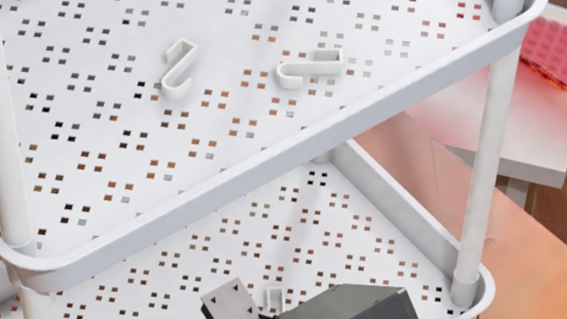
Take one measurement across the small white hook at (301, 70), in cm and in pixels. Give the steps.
Physical size ≈ 4.2 cm
Opposite edges: (276, 80), (342, 55)
Apparent size = √((342 - 276)² + (80 - 55)²) = 71 px
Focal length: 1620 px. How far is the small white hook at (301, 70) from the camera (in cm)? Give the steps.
Distance from the camera = focal length · physical size / apparent size = 1620 · 4.2 / 71 = 95.8 cm
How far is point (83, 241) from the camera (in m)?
0.870
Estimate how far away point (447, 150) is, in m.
1.344
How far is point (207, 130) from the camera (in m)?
0.920
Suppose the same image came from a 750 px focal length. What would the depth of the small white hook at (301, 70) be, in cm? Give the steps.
Distance from the camera = focal length · physical size / apparent size = 750 · 4.2 / 71 = 44.4 cm
